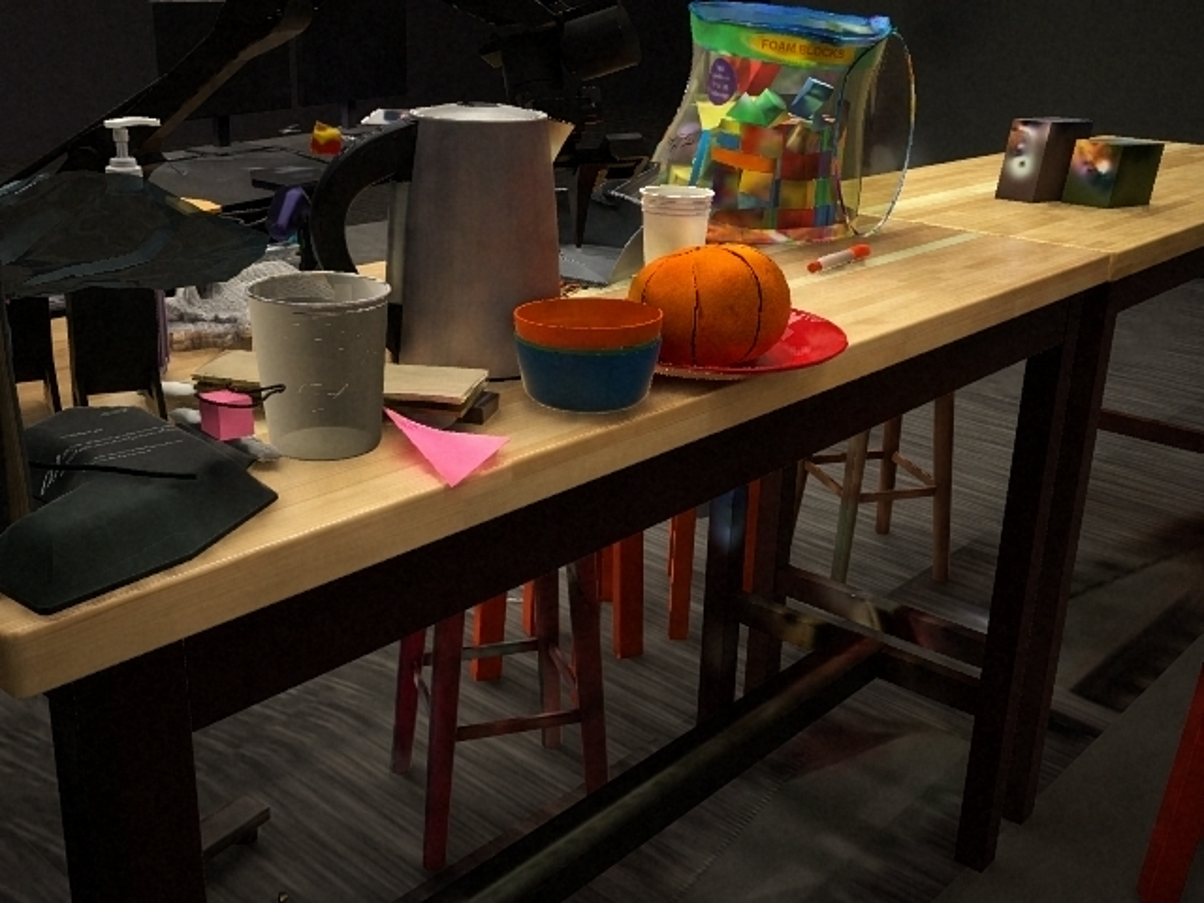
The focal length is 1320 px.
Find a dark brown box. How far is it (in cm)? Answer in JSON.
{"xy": [1039, 179], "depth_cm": 215.4}
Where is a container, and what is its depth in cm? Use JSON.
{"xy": [335, 313], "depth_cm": 87.2}
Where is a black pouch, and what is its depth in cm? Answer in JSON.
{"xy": [132, 465], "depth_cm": 81.6}
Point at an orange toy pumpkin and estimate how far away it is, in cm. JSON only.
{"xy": [689, 288], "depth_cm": 112.8}
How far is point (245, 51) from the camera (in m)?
1.316
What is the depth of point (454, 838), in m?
2.096
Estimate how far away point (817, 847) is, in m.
2.111
